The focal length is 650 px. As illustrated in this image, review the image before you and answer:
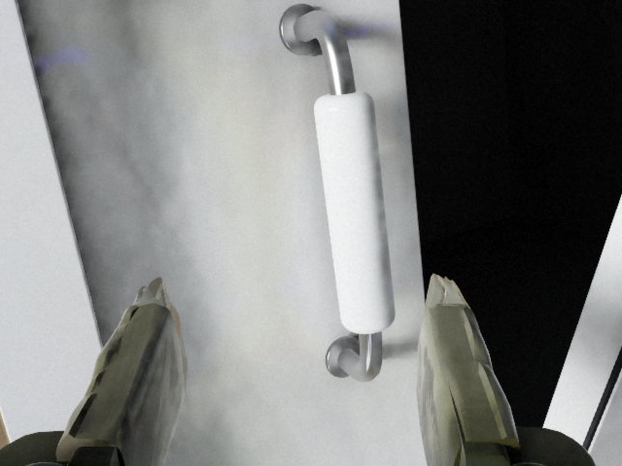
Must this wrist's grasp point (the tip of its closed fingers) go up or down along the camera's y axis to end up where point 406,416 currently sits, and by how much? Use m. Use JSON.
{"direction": "down", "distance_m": 0.057}

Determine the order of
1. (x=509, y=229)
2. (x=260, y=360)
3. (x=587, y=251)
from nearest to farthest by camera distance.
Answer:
(x=260, y=360)
(x=587, y=251)
(x=509, y=229)

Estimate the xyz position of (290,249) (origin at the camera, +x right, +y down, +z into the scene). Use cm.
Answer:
(-0.7, 0.6, 22.2)

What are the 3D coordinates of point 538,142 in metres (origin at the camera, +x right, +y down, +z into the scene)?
(0.351, -0.140, 0.984)

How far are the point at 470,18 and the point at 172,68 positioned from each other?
860 millimetres

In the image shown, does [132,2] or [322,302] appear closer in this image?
[132,2]

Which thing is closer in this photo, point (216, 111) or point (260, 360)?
point (216, 111)

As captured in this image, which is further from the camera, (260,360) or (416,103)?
(416,103)

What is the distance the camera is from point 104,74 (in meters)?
0.183

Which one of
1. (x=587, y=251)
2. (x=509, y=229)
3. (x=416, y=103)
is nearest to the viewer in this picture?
(x=587, y=251)

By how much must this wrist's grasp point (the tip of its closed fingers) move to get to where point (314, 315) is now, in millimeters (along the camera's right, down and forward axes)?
(3, 11, 93)

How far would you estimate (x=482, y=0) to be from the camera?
96.1 cm

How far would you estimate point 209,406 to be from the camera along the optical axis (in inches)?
8.63

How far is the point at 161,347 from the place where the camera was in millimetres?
114

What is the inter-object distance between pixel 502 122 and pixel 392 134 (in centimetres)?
85.4

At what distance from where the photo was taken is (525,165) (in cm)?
102.1

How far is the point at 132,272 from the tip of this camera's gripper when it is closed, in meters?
0.079

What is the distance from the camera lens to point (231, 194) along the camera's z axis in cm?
20.8

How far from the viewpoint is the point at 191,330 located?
211 mm

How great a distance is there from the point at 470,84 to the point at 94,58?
34.46 inches

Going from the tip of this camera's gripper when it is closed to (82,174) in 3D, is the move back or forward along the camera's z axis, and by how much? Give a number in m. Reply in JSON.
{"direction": "forward", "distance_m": 0.047}

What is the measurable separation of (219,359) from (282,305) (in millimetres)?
28

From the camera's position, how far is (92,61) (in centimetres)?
18.1

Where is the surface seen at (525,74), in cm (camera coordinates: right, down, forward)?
(32.7, -24.2, 97.5)

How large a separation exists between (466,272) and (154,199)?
71.5 centimetres

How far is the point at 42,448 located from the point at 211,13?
0.453 feet

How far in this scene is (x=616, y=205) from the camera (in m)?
0.887
